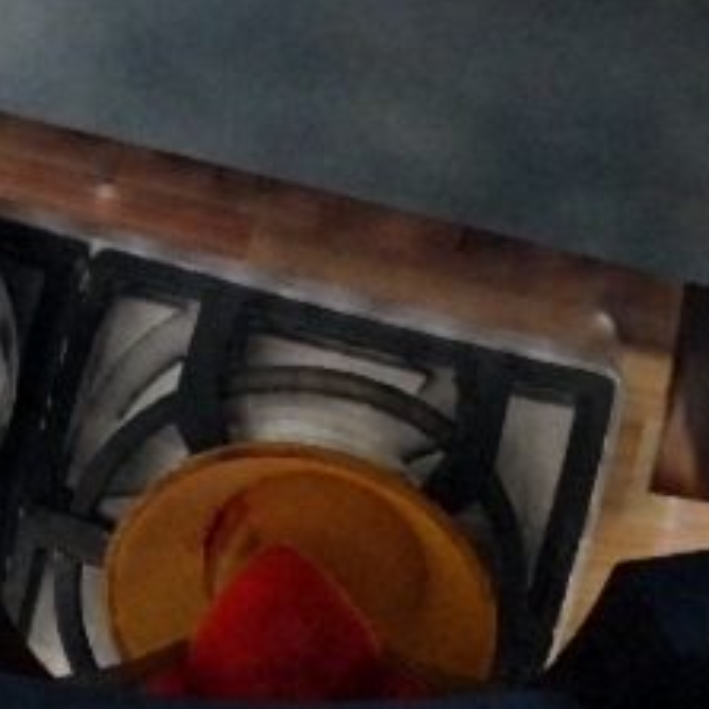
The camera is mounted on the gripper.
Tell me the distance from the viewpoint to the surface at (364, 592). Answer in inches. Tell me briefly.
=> Measured from the camera, the surface at (364, 592) is 6.4 inches away.
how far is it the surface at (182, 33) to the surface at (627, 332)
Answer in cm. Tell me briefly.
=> From the surface at (182, 33) to the surface at (627, 332) it is 16.5 centimetres.
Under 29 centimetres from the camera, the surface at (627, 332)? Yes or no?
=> yes
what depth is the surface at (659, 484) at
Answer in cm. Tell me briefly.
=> The surface at (659, 484) appears at a camera distance of 19.9 centimetres.
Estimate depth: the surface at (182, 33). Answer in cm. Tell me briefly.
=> The estimated depth of the surface at (182, 33) from the camera is 7.8 centimetres.
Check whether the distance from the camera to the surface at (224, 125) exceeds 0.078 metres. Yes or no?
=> yes
